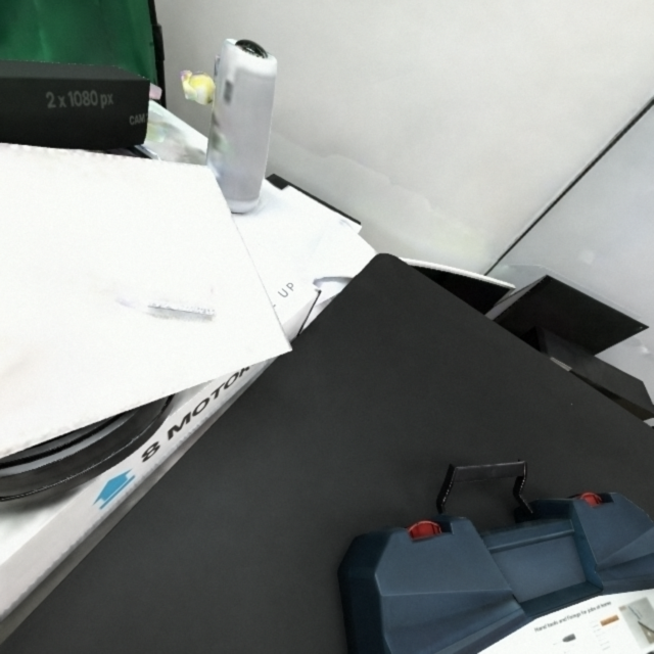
What's the distance to point 615,393 from the camera position?
a. 234.4 cm b. 167.2 cm c. 85.1 cm d. 119.3 cm
Answer: d. 119.3 cm
I want to know how far point 508,171 is from point 545,162.
a. 10.9 cm b. 36.6 cm c. 19.9 cm
Answer: a. 10.9 cm
Is it the case that point 545,162 is closer to the camera than point 120,376?
a. Yes b. No
Answer: b. No
Is point 508,171 or point 35,143 the nearer one?
a. point 508,171 b. point 35,143
Answer: b. point 35,143
From this vantage point, how far off is point 551,357?
a. 13.4 cm b. 27.7 cm c. 57.2 cm d. 118.1 cm
Answer: d. 118.1 cm
Give me the direct distance from point 615,393 to point 35,143.
a. 322.6 cm b. 171.3 cm
Answer: b. 171.3 cm
